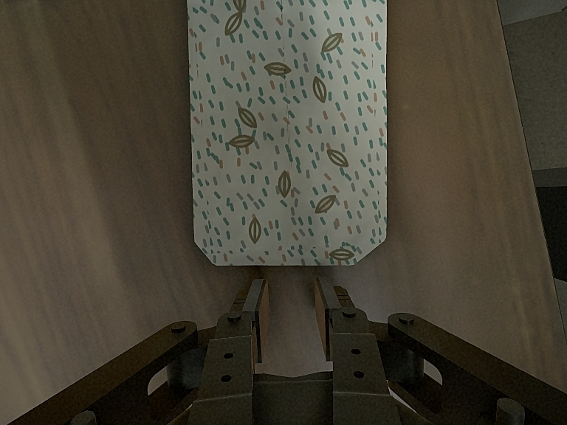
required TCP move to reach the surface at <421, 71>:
6 centimetres to the right, then 11 centimetres up, then 2 centimetres forward
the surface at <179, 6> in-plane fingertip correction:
5 centimetres to the left, then 14 centimetres up
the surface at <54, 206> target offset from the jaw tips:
12 centimetres to the left, then 4 centimetres up, then 1 centimetre forward
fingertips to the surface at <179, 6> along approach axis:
2 centimetres
